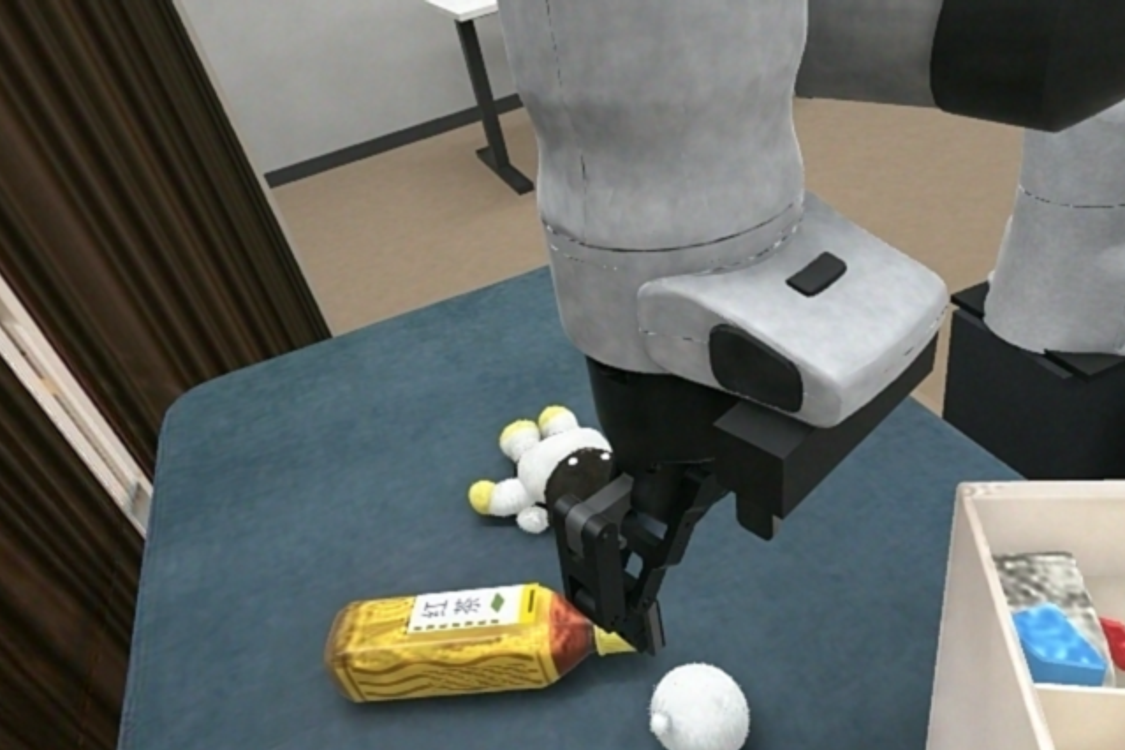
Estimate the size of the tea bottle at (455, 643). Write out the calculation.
Real size ≈ 18.5 cm
Endpoints: (324, 656), (594, 630)
Size in the image = sqrt((594 - 324)^2 + (656 - 630)^2) = 271 px
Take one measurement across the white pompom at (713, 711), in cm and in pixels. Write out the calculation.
Real size ≈ 5.7 cm
Endpoints: (651, 711), (747, 711)
Size in the image = 747 - 651 = 96 px
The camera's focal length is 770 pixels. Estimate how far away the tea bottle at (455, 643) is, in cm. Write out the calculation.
Depth = focal length * real size / size in the image = 770 * 18.5 / 271 = 52.6 cm
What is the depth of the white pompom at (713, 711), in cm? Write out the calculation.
Depth = focal length * real size / size in the image = 770 * 5.7 / 96 = 45.7 cm
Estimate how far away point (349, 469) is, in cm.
78.1
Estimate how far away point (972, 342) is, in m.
0.787
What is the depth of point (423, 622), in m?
0.532
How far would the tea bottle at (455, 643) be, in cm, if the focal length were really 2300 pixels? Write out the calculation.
Depth = focal length * real size / size in the image = 2300 * 18.5 / 271 = 157.0 cm
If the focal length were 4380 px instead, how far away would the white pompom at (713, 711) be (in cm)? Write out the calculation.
Depth = focal length * real size / size in the image = 4380 * 5.7 / 96 = 260.1 cm
